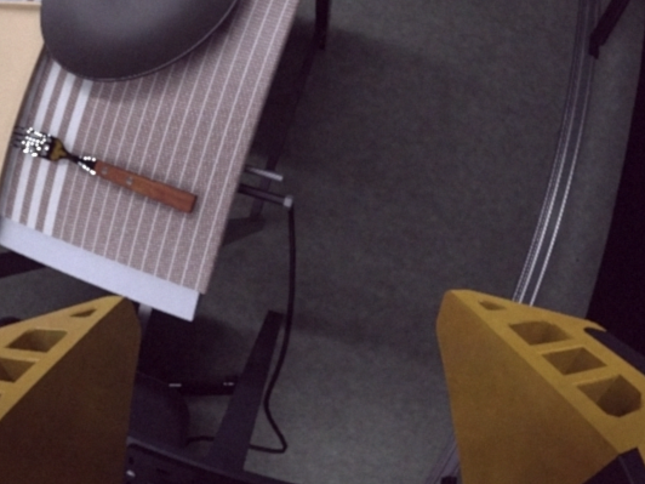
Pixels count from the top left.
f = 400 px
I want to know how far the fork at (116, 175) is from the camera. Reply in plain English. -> 12 inches.
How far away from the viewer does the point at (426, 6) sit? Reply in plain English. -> I'd estimate 39 inches.
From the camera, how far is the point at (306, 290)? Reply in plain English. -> Somewhere near 41 inches.
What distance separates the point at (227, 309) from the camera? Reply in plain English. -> Close to 41 inches.
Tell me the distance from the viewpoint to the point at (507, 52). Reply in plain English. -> Close to 40 inches.
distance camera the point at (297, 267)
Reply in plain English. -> Close to 41 inches.
